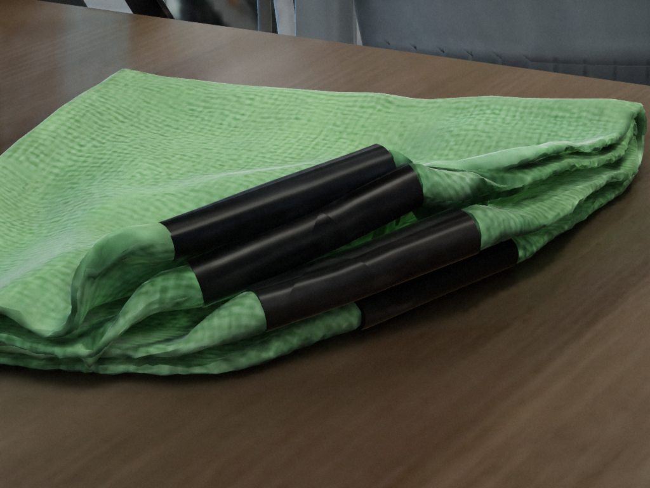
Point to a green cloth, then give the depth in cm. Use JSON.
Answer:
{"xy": [170, 258], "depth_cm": 30.5}

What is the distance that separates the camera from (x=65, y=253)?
327mm

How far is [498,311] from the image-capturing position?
1.091 ft

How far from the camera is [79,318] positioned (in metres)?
0.30

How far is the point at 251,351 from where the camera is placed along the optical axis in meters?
0.31

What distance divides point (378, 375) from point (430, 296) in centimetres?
3.1

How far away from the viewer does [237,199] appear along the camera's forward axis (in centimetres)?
30.8

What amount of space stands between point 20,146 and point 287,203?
0.11m

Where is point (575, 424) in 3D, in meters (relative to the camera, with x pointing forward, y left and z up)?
(0.288, -0.046, -0.033)

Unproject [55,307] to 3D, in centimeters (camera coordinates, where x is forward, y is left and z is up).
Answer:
(31.2, 5.4, -1.3)

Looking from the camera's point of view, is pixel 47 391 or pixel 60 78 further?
pixel 60 78

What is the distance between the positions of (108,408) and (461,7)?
2.603ft

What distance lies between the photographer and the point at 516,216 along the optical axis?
1.090ft

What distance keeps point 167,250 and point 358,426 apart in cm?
5.0

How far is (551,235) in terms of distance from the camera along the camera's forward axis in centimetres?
36.1

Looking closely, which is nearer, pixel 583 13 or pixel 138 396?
pixel 138 396

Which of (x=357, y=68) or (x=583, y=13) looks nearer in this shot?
(x=357, y=68)

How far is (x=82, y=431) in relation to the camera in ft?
0.96
